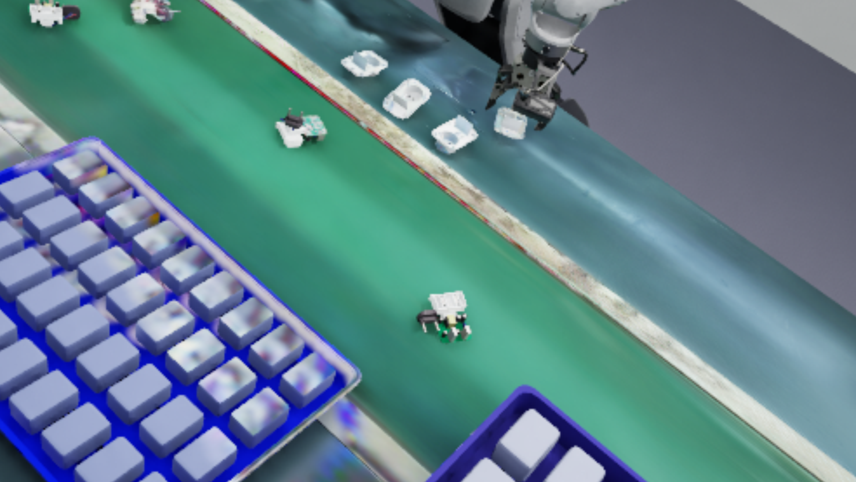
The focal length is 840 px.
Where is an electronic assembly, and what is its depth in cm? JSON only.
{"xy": [449, 303], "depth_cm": 116.4}
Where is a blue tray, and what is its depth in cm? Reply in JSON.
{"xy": [84, 354], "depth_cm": 92.1}
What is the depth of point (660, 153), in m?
3.008
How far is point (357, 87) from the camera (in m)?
1.482
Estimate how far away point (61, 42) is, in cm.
133.1
